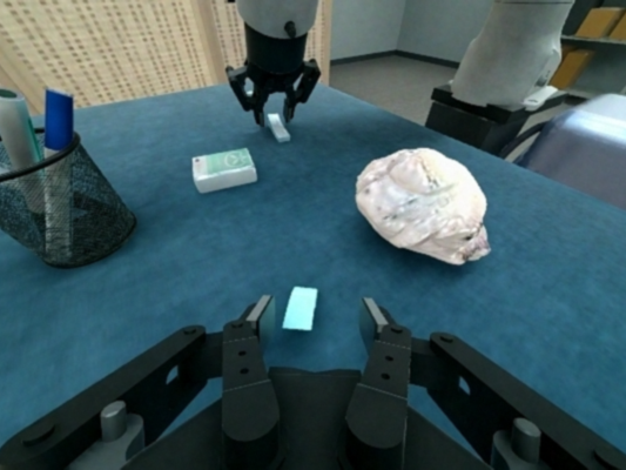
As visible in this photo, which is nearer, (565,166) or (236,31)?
(565,166)

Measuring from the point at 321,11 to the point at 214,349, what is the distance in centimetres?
125.1

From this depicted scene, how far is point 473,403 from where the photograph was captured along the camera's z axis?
7.5 centimetres

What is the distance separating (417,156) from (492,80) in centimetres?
41.8

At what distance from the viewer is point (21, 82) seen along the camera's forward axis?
1.918 feet

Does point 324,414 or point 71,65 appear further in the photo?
point 71,65

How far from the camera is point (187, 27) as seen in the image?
2.515 ft

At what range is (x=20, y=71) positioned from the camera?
1.892 ft

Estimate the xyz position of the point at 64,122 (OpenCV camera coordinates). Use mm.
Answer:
(-192, -86, 175)

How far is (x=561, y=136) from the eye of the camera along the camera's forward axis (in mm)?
405

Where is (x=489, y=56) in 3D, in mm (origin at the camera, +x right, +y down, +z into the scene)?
(312, -318, 419)

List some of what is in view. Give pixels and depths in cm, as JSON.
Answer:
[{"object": "pale pink lumpy mass", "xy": [446, 212], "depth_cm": 17.2}]

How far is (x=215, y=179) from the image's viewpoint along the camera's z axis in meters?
0.28

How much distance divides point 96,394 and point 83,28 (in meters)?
0.99

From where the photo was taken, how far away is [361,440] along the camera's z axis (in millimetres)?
45

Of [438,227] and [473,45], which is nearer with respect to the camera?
[438,227]

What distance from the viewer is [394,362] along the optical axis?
7.3 cm

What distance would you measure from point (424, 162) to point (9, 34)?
982 mm
